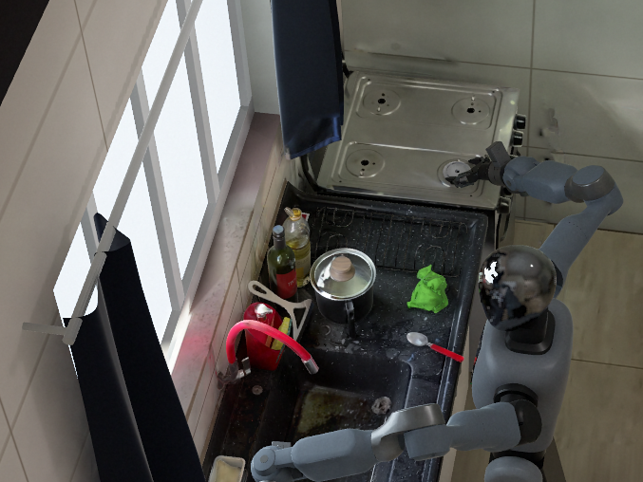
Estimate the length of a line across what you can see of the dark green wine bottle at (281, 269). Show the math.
True size ≈ 7.2 cm
Endpoints: (268, 271), (296, 268)
Apparent size = √((296 − 268)² + (271 − 268)²) = 28 px
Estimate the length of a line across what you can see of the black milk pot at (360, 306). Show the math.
True size ≈ 12.7 cm
Endpoints: (322, 315), (370, 311)
Apparent size = √((370 − 322)² + (315 − 311)²) = 48 px
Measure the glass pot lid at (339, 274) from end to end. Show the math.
True size ≈ 17.5 cm
Endpoints: (309, 274), (375, 274)
Apparent size = 375 − 309 = 66 px
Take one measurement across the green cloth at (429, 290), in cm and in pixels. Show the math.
True size ≈ 10.4 cm
Endpoints: (426, 310), (433, 272)
Apparent size = √((433 − 426)² + (310 − 272)²) = 39 px
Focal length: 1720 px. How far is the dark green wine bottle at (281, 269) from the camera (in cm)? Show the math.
Distance = focal length × true size / apparent size = 1720 × 7.2 / 28 = 442.3 cm
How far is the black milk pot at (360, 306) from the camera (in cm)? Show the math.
Distance = focal length × true size / apparent size = 1720 × 12.7 / 48 = 455.1 cm
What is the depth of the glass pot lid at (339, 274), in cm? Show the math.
Distance = focal length × true size / apparent size = 1720 × 17.5 / 66 = 456.1 cm
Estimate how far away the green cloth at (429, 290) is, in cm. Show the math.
Distance = focal length × true size / apparent size = 1720 × 10.4 / 39 = 458.7 cm
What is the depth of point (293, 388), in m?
4.566
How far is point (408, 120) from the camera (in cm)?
506.8
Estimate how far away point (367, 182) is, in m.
4.904
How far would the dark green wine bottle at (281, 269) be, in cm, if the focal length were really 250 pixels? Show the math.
Distance = focal length × true size / apparent size = 250 × 7.2 / 28 = 64.3 cm
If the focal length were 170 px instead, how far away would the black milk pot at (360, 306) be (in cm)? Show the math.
Distance = focal length × true size / apparent size = 170 × 12.7 / 48 = 45.0 cm
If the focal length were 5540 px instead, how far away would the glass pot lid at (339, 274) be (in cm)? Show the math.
Distance = focal length × true size / apparent size = 5540 × 17.5 / 66 = 1468.9 cm
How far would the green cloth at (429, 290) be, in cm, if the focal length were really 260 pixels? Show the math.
Distance = focal length × true size / apparent size = 260 × 10.4 / 39 = 69.3 cm
